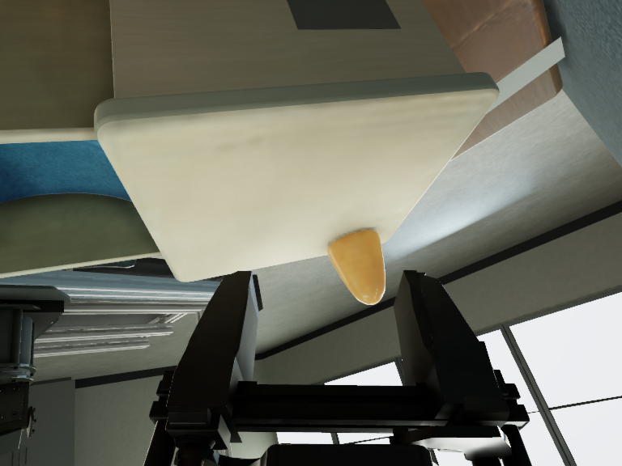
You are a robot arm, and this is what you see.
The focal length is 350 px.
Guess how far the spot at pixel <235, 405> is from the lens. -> 94 mm
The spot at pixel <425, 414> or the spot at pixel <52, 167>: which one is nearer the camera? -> The spot at pixel <425, 414>
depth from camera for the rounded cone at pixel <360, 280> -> 218 mm
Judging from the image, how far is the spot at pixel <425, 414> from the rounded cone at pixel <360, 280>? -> 128 mm
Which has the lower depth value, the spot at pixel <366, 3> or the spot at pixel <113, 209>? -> The spot at pixel <366, 3>
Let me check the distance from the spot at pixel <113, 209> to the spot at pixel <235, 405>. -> 175 mm
